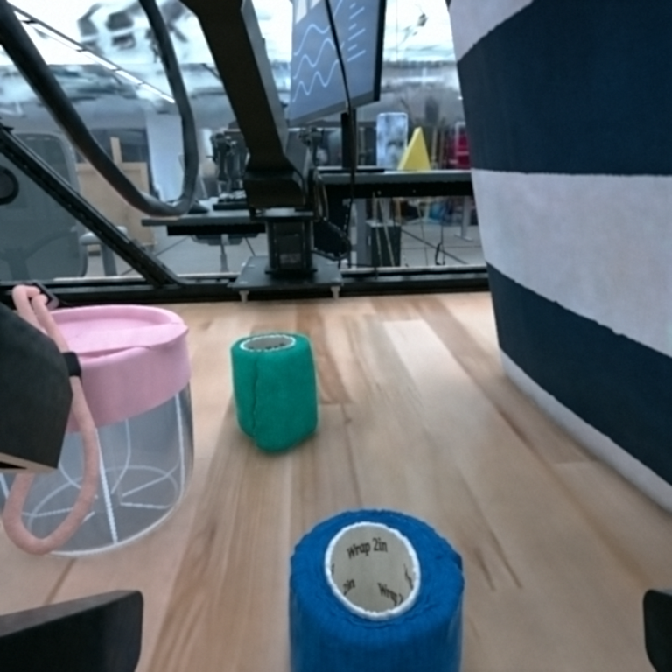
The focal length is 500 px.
From the look of it, the point at <227, 509> is 0.24 m from the camera.
Seen from the camera, the green bandage roll located at <275, 423> lies at a depth of 0.28 m.
Looking through the camera, the point at <579, 592> is about 0.19 m away.
The point at <177, 584> is at a depth of 0.19 m.
The real-world distance between the green bandage roll located at <275, 423> and the point at <162, 331> is approximately 0.09 m.
A straight line from the point at <177, 584> to the point at <579, 592> would be 0.15 m long.
The point at <237, 547> sits 0.21 m from the camera.
The depth of the point at <162, 331> is 0.21 m.
